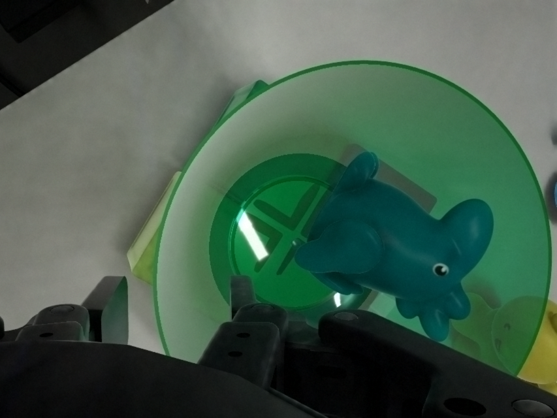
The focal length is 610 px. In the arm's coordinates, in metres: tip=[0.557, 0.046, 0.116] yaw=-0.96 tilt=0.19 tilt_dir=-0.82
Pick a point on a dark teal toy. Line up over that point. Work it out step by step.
Dark teal toy: pixel (385, 247)
Going straight down, the gripper lands at: (164, 277)
Error right in the picture ~ 0.090 m
Error up in the picture ~ 0.007 m
Picture right, in the arm's axes = (cos(yaw), sin(yaw)) = (cos(-0.96), sin(-0.96)) = (0.574, -0.819)
Picture up, in the arm's axes = (-sin(yaw), cos(yaw)) = (0.819, 0.574)
Move = error right * picture right + error up * picture up = 0.090 * (0.574, -0.819) + 0.007 * (0.819, 0.574) = (0.057, -0.070) m
New position = tip + move = (0.557, 0.046) + (0.057, -0.070) = (0.614, -0.024) m
Distance to move = sqrt(0.057**2 + (-0.070)**2) = 0.090 m
Already lined up (within 0.02 m)? 0.090 >= 0.02, so no
